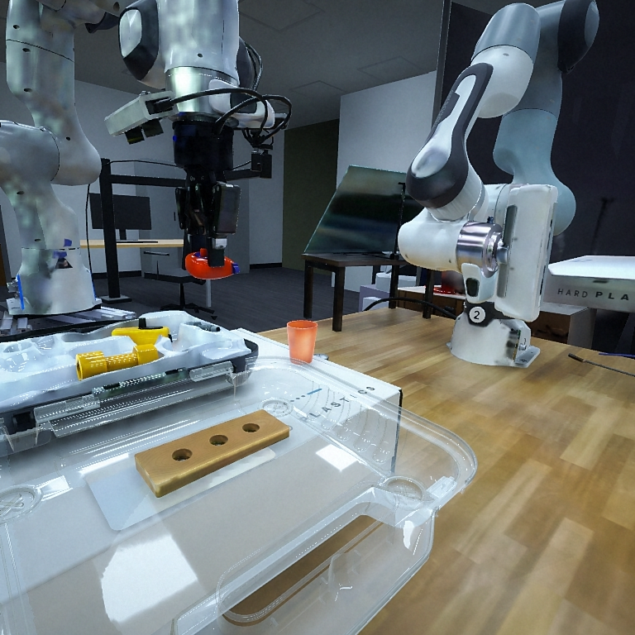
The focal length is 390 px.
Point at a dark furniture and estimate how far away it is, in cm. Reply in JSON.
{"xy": [328, 261], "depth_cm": 104.7}
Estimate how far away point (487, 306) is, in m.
0.846
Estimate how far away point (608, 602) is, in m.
0.321
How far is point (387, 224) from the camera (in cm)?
118.6
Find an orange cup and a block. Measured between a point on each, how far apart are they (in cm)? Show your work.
Orange cup: at (304, 349), depth ≈ 50.1 cm
Block: at (198, 447), depth ≈ 29.2 cm
Offset in the image plane ≈ 9.3 cm
Depth offset = 50.1 − 29.2 = 20.9 cm
Straight-line distance = √(offset in the image plane² + depth offset²) = √(9.3² + 20.9²) = 22.9 cm
